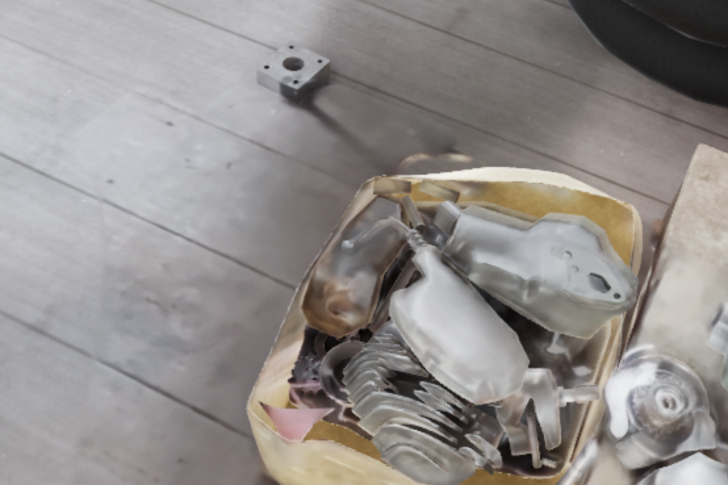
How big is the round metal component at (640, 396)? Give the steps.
Physical size ~ 8.4 cm
Opposite edges: (604, 402), (704, 386)
Apparent size = sqrt((704 - 604)**2 + (402 - 386)**2) = 101 px
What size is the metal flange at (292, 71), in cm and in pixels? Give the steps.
Physical size ~ 7.5 cm
Opposite edges: (266, 58), (320, 85)
Apparent size = sqrt((320 - 266)**2 + (85 - 58)**2) = 60 px
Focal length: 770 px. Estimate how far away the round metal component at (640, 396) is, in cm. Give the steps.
Depth = focal length * physical size / apparent size = 770 * 8.4 / 101 = 64.0 cm
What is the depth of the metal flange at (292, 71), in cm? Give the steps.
Depth = focal length * physical size / apparent size = 770 * 7.5 / 60 = 96.2 cm
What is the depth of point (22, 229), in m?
0.804
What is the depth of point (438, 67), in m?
1.050
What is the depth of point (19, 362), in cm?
71.1
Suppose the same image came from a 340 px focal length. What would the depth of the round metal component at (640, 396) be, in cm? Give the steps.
Depth = focal length * physical size / apparent size = 340 * 8.4 / 101 = 28.3 cm
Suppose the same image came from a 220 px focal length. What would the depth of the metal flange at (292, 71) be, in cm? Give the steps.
Depth = focal length * physical size / apparent size = 220 * 7.5 / 60 = 27.5 cm
